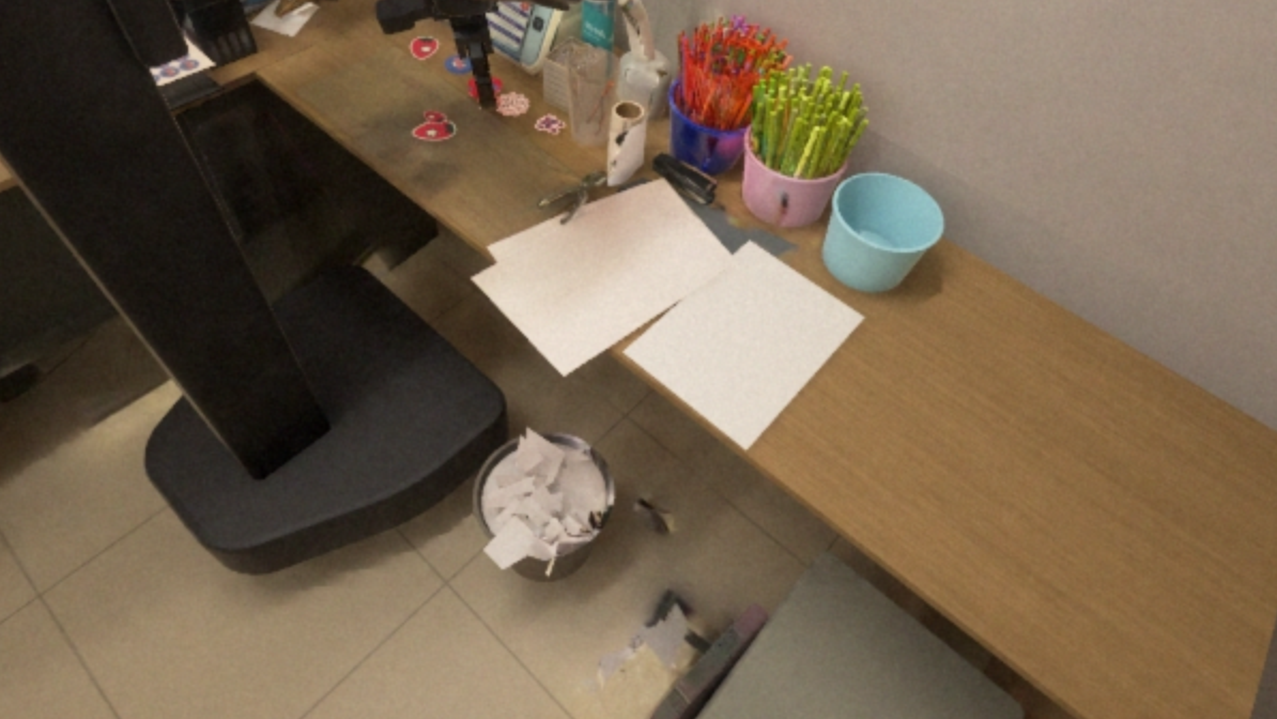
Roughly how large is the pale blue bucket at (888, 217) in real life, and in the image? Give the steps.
Actual size ≈ 18.1 cm
Edge pixels: (872, 293), (895, 175)
Apparent size = √((895 - 872)² + (293 - 175)²) = 120 px
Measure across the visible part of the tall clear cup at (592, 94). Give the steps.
Actual size ≈ 15.8 cm
Edge pixels: (592, 47), (592, 147)
Apparent size = 147 - 47 = 100 px
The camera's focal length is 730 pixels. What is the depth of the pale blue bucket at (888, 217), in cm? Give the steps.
Distance = focal length · actual size / apparent size = 730 · 18.1 / 120 = 110.1 cm
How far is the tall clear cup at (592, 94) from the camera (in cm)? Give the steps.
Distance = focal length · actual size / apparent size = 730 · 15.8 / 100 = 115.3 cm
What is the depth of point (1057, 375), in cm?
102.8
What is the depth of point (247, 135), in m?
1.44
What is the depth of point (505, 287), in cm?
102.8
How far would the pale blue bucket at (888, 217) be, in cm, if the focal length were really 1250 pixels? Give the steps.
Distance = focal length · actual size / apparent size = 1250 · 18.1 / 120 = 188.5 cm
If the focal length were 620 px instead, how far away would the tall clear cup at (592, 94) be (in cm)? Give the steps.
Distance = focal length · actual size / apparent size = 620 · 15.8 / 100 = 98.0 cm
